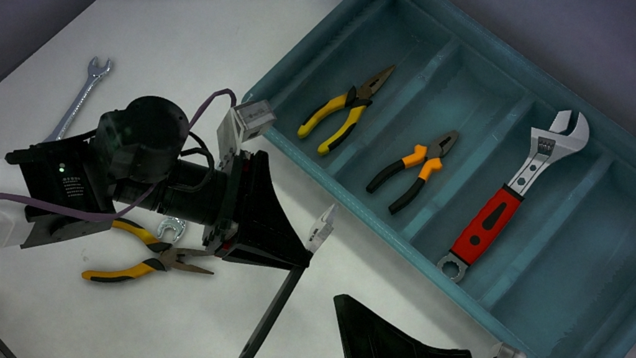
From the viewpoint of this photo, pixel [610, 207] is 81.8 cm away.
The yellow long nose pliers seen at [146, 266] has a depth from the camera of 80.3 cm.
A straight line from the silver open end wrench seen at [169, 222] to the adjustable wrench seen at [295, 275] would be 25.9 cm long.
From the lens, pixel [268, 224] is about 63.4 cm away.
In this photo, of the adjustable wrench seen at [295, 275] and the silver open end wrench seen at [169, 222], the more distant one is the silver open end wrench.
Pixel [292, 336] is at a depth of 78.4 cm.
